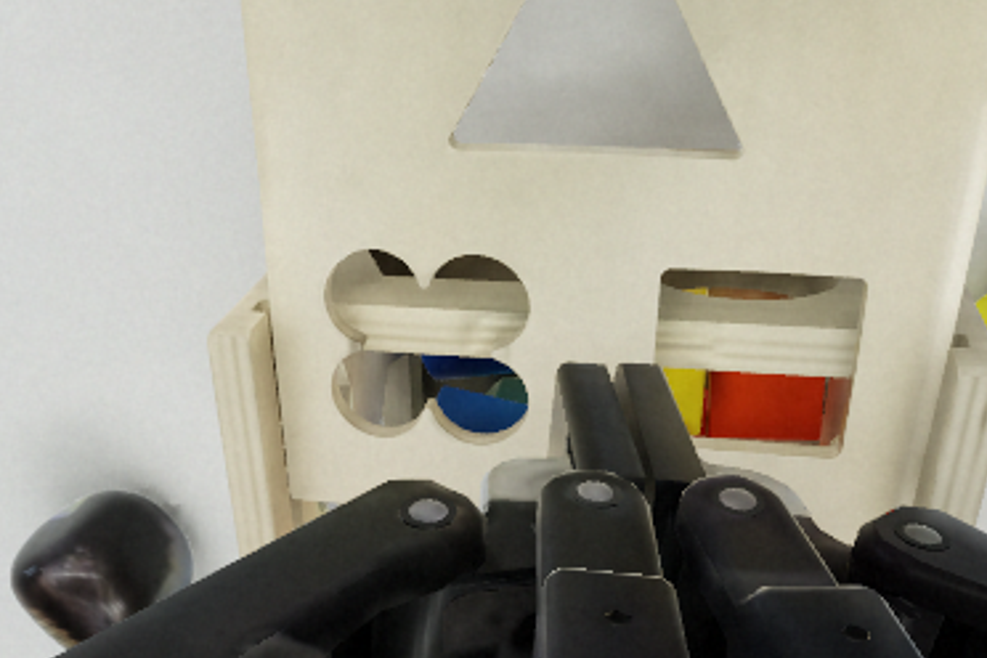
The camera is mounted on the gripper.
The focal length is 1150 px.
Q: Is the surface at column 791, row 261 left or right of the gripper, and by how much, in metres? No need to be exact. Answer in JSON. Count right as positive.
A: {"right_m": 0.04}
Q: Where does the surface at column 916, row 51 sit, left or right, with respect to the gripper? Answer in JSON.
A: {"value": "right"}
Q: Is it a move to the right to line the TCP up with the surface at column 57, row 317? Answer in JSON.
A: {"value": false}
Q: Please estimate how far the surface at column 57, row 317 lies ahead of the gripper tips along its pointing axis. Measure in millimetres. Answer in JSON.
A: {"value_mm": 207}
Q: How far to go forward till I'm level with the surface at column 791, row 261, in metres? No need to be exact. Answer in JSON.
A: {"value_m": 0.03}
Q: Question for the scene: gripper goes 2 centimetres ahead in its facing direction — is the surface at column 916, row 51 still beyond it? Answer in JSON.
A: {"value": true}
